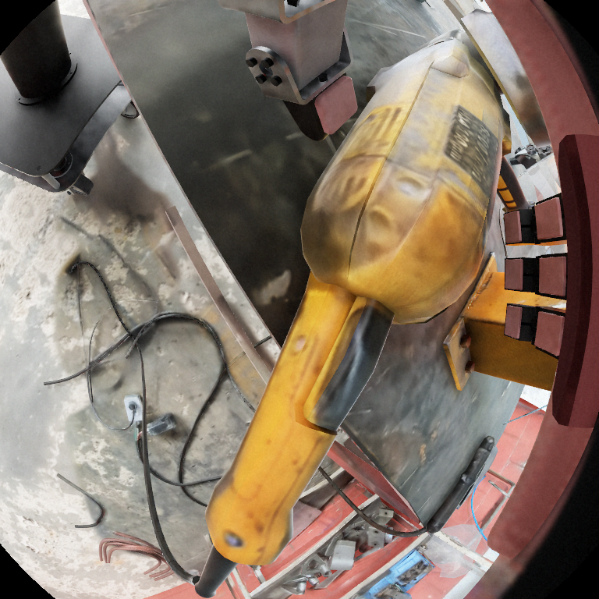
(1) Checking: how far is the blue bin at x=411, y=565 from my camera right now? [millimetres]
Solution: 630mm
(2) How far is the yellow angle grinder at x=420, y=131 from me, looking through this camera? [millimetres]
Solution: 101mm
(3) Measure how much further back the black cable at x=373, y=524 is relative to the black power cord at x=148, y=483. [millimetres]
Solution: 176mm
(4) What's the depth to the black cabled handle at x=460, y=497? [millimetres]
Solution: 338mm
